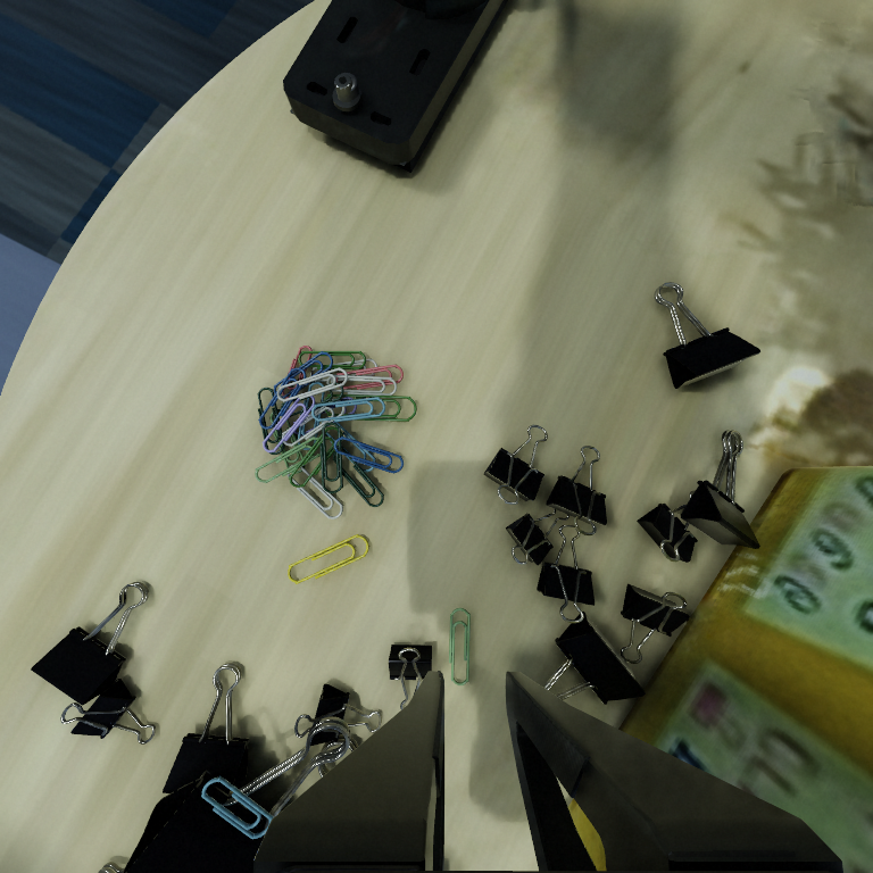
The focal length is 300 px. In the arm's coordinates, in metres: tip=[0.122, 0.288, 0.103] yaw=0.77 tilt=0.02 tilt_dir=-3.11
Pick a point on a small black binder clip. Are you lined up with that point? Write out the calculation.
Small black binder clip: pixel (107, 703)
Spot straight below the gripper: (465, 634)
Offset right in the image ≈ -0.160 m
Offset up in the image ≈ -0.027 m
Image right, in the arm's axes = (cos(yaw), sin(yaw)) = (cos(0.77), sin(0.77)) = (0.718, 0.696)
Image up, in the arm's axes = (-sin(yaw), cos(yaw)) = (-0.696, 0.718)
Move = offset right × image right + offset up × image up = -0.160 × (0.718, 0.696) + (-0.027) × (-0.696, 0.718) = (-0.096, -0.131) m
Goal = tip + move = (0.122, 0.288) + (-0.096, -0.131) = (0.026, 0.157) m
Length of the move = √((-0.096)² + (-0.131)²) = 0.162 m
Lined up (within 0.02 m)? 0.162 ≥ 0.02, so no
